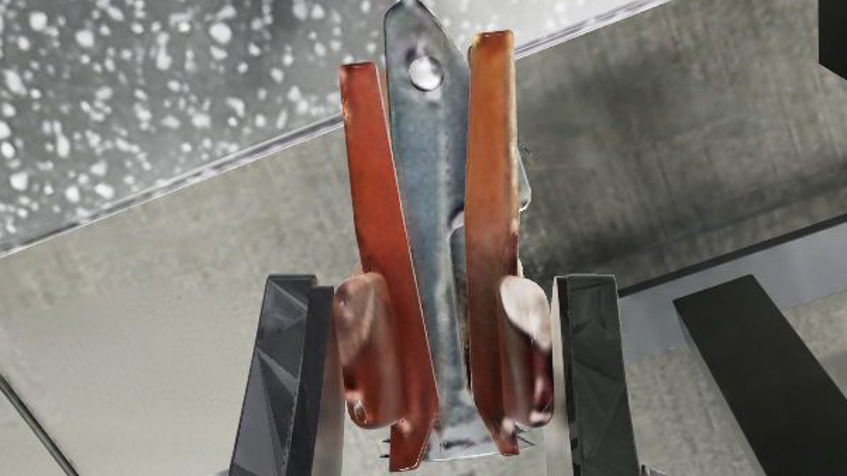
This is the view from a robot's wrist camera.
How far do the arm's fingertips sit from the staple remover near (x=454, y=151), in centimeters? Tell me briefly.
Around 2.3 cm, I'd say.
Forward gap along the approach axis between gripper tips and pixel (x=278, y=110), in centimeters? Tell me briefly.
Something like 5.4 cm.
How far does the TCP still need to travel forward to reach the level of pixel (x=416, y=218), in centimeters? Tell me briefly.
Roughly 1.2 cm ahead of the tips.
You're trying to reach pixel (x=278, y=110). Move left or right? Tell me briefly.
Left for pixel (x=278, y=110).
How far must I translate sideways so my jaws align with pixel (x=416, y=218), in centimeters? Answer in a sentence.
It comes to 0.3 cm to the left.
